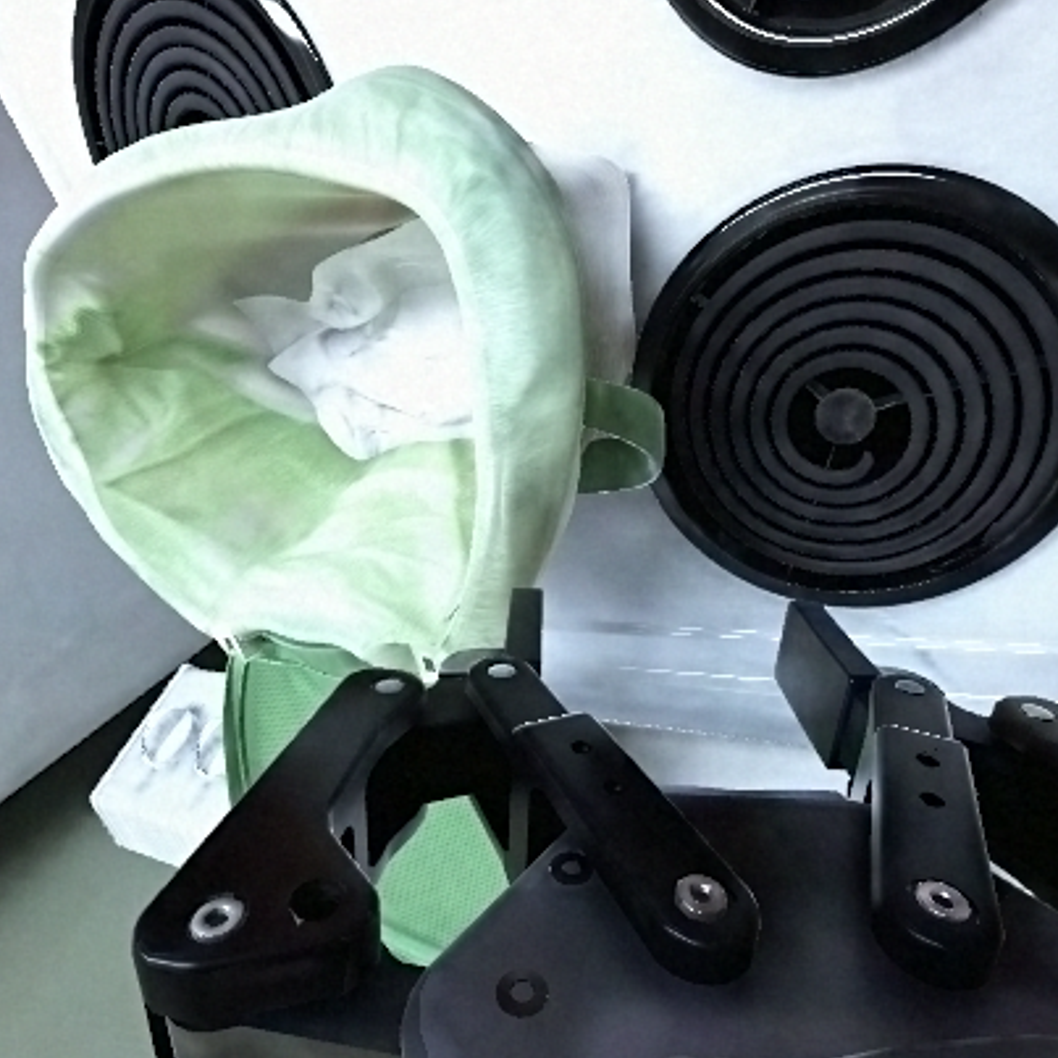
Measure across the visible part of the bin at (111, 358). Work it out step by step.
Real size ≈ 30.1 cm
Edge pixels: (92, 521), (629, 246)
Size in the image = √((629 - 92)² + (521 - 246)²) = 603 px
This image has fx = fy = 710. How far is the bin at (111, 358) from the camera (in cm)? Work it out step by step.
Depth = focal length × real size / size in the image = 710 × 30.1 / 603 = 35.4 cm
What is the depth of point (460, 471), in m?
0.405
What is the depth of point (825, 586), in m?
0.455
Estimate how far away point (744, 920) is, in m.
0.070
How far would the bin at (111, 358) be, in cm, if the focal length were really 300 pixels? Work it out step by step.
Depth = focal length × real size / size in the image = 300 × 30.1 / 603 = 15.0 cm
